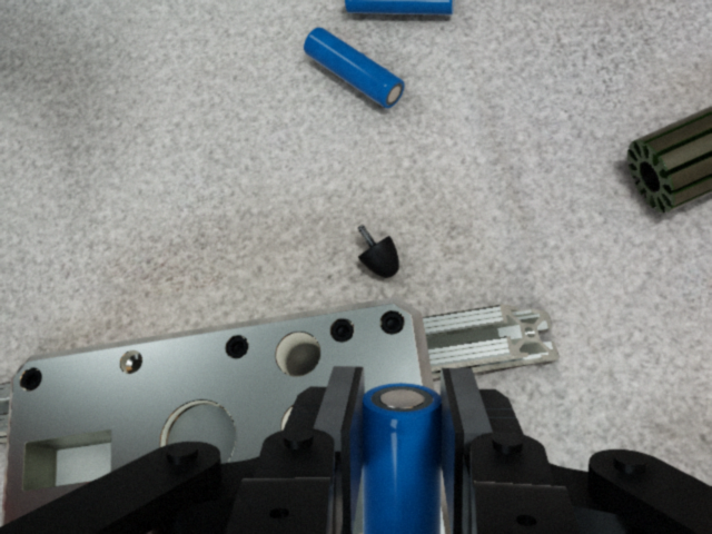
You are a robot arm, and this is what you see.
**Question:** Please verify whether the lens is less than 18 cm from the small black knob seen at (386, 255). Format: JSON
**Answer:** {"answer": false}

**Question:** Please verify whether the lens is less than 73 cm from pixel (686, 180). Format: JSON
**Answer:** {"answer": true}

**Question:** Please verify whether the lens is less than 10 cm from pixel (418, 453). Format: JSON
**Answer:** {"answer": false}

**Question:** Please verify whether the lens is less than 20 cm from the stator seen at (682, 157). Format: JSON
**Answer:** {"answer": false}

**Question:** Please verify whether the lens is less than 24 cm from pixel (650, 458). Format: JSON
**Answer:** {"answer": true}

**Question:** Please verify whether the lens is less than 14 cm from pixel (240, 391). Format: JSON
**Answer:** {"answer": false}

